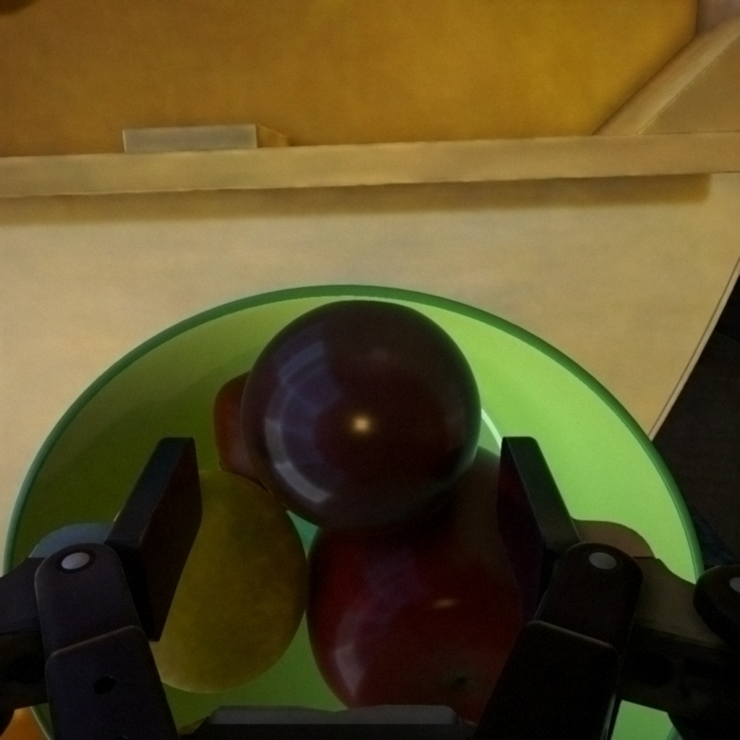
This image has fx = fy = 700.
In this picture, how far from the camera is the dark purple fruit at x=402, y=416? The dark purple fruit at x=402, y=416 has a depth from the camera of 5.5 inches.
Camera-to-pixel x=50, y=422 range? Pixel x=50, y=422 is at a depth of 9.2 inches.
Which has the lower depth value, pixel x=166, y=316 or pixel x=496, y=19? Depth-wise, of pixel x=166, y=316 and pixel x=496, y=19, the nearer is pixel x=496, y=19.
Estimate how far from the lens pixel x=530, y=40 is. In this image, the depth of pixel x=530, y=40 is roughly 7.6 inches.
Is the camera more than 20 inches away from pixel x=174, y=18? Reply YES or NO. NO
